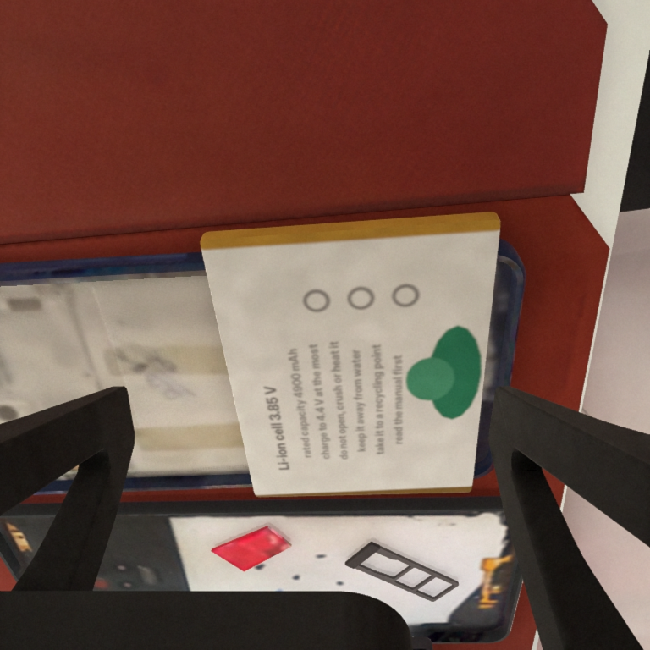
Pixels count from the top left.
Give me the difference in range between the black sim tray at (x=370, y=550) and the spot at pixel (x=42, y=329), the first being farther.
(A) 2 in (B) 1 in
A

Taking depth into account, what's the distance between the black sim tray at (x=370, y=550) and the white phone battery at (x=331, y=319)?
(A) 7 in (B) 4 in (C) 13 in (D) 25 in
B

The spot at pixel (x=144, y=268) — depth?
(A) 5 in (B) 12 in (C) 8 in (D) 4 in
A

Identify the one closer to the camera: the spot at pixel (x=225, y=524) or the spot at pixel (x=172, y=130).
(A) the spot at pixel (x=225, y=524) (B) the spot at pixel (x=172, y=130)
B

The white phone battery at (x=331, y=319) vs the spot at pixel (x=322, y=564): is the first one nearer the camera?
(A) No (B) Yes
B

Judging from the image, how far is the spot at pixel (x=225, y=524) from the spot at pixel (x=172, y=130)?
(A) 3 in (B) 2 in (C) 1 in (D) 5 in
D

